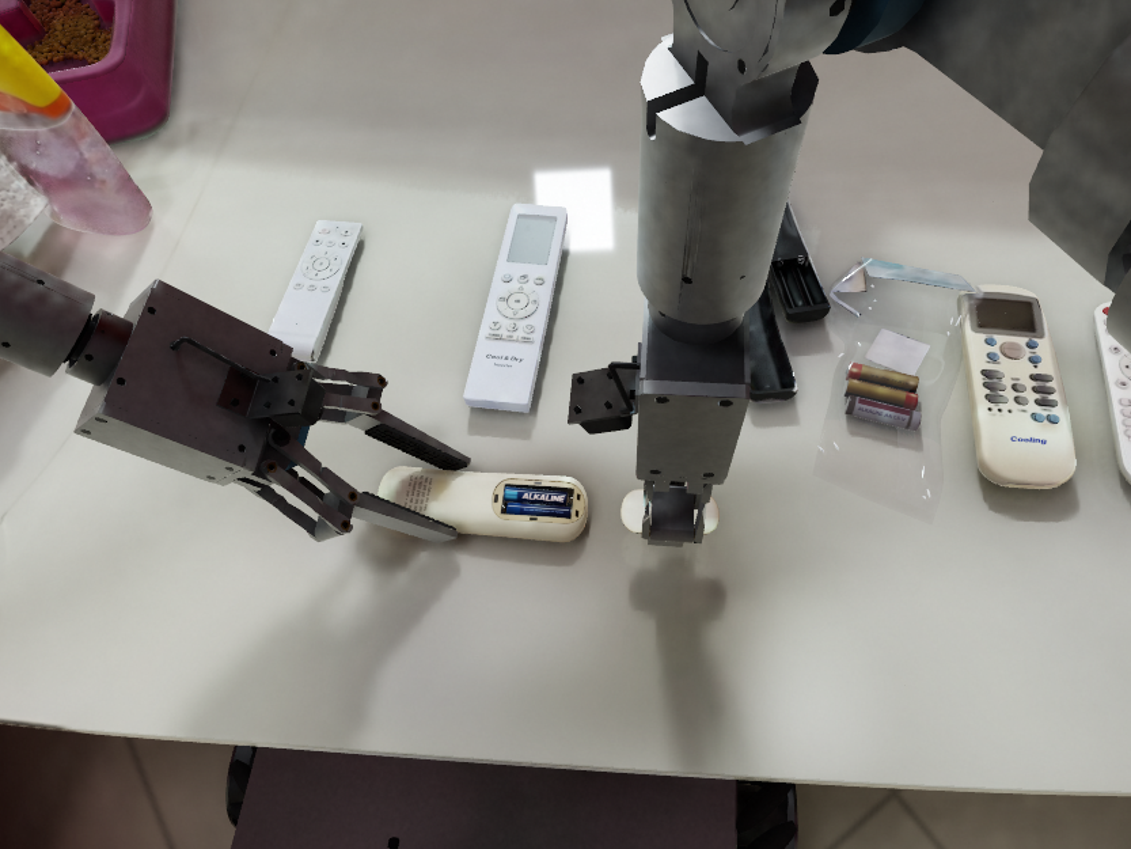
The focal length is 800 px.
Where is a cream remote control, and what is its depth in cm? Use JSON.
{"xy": [418, 492], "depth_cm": 54.7}
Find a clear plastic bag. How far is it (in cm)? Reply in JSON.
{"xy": [881, 393], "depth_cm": 56.0}
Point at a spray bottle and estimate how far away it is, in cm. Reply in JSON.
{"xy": [93, 203], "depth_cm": 65.7}
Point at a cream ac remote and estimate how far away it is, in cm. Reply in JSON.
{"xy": [1006, 435], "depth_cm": 53.1}
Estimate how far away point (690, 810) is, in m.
0.873
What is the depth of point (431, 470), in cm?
55.7
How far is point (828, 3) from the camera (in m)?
0.168
